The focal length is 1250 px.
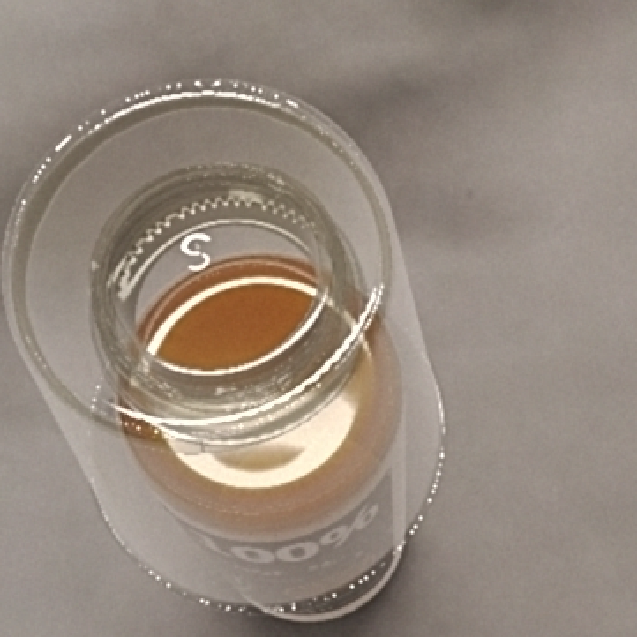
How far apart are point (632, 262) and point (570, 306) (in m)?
0.023

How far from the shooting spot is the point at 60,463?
0.356 meters

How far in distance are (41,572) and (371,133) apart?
16.3 cm

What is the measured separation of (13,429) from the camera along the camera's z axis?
0.361 m

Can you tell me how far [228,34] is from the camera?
40.2 cm

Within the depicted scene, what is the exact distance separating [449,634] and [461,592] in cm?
1.2

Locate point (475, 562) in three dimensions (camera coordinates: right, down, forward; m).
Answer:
(0.043, 0.066, 0.339)

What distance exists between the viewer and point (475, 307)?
0.364m

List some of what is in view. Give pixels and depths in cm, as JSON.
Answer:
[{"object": "transparent cup", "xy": [226, 217], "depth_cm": 17.1}]

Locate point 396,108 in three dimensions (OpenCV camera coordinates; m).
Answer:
(0.024, -0.065, 0.389)

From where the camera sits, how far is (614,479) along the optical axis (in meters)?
0.344

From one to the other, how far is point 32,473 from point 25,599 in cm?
3.5

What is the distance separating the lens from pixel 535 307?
1.191 feet

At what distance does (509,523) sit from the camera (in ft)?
1.123

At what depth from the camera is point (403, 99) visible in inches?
15.34
